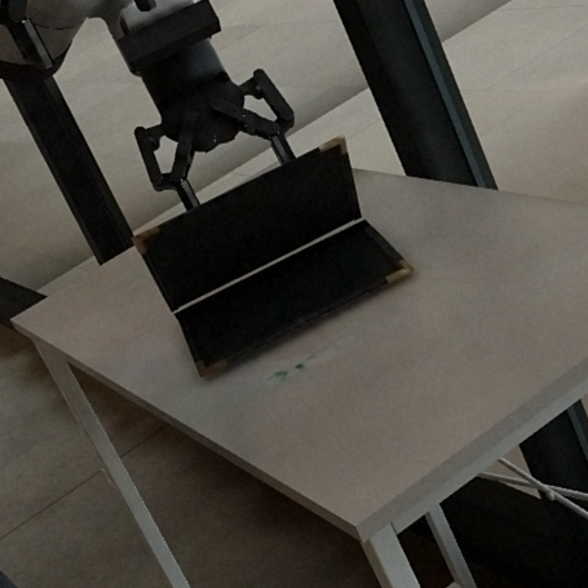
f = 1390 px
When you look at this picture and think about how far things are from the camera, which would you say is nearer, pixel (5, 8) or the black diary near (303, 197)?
pixel (5, 8)

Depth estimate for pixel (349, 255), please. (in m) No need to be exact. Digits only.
1.4

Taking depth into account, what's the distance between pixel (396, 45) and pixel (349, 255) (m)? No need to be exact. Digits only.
0.3

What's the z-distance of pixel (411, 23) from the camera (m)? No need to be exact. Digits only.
1.6

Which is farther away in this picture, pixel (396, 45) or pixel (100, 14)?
pixel (396, 45)

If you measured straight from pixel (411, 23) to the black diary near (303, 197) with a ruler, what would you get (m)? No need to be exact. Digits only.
0.3

